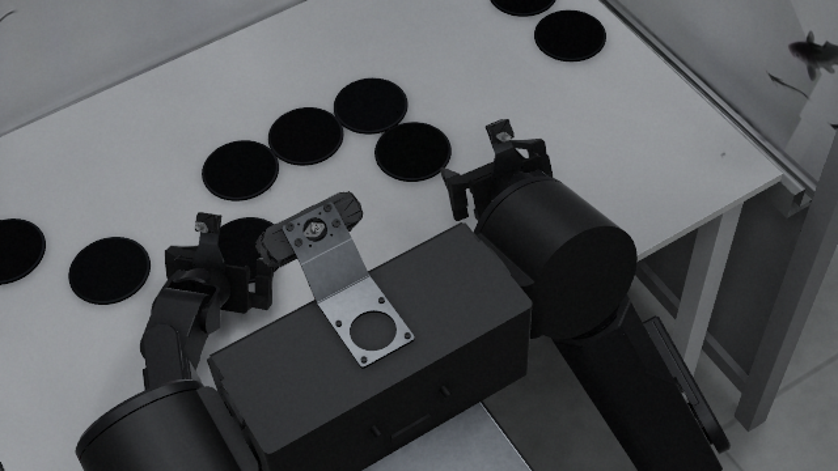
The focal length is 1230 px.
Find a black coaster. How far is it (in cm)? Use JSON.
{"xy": [419, 161], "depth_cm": 178.6}
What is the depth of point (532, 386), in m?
2.403
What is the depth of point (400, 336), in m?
1.030
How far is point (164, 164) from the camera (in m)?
1.807
